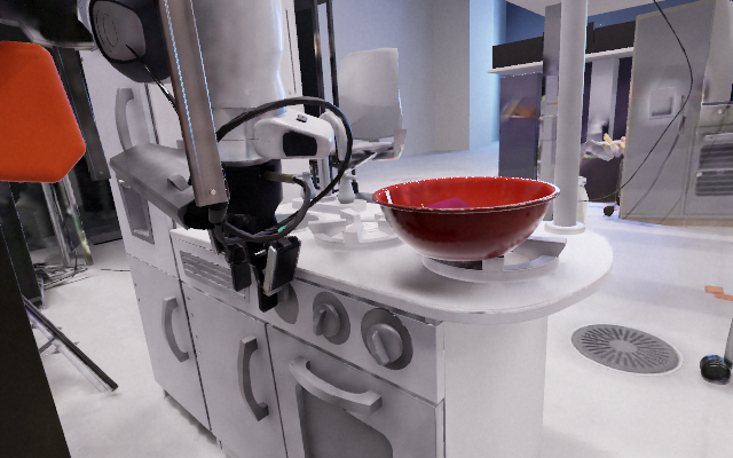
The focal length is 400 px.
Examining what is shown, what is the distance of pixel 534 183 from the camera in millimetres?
372

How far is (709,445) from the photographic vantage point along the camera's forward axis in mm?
694

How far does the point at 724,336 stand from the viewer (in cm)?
101.4

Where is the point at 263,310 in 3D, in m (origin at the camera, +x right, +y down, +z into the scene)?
(-0.114, 0.091, 0.446)

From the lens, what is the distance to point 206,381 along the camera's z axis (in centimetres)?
69.2

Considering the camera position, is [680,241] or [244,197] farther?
[680,241]

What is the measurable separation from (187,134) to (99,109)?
0.655 metres

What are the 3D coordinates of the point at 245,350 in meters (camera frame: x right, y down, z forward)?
(-0.157, 0.159, 0.523)

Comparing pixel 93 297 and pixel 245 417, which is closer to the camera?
pixel 245 417

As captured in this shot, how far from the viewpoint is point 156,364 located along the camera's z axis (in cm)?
86.8

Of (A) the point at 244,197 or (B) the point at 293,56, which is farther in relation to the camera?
(B) the point at 293,56

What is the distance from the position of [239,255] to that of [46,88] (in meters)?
0.306

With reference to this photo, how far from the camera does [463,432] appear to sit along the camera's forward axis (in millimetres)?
391

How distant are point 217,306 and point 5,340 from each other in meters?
0.342

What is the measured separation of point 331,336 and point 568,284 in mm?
231

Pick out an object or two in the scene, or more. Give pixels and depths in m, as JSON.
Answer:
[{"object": "toy oven knob", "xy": [386, 338], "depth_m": 0.354}, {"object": "toy tap knob", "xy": [347, 198], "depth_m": 0.669}, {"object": "red bowl", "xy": [452, 231], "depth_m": 0.298}, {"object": "toy cupboard door", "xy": [234, 388], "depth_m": 0.625}, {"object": "toy kitchen door", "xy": [186, 387], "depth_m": 0.773}]

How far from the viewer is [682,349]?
38.16 inches

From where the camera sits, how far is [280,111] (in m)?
0.358
